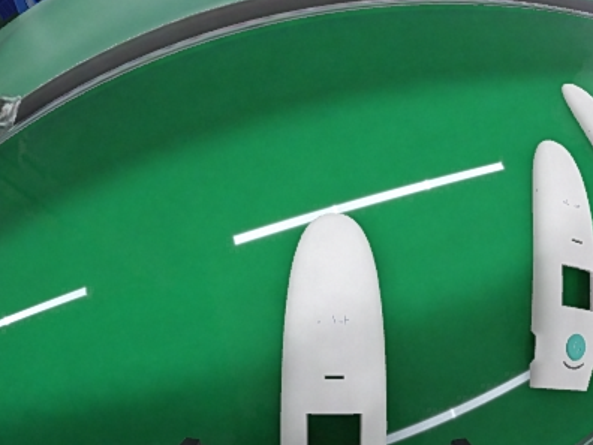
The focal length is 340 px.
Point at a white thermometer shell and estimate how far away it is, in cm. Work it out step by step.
Pixel: (327, 247)
Opposite edges: (281, 377), (386, 377)
Size in pixels = 386 - 281 = 105 px
Physical size ≈ 3.9 cm
Distance = focal length × physical size / size in pixels = 340 × 3.9 / 105 = 12.6 cm
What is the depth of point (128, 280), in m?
0.138
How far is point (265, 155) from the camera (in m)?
0.158
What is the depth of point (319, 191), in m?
0.151
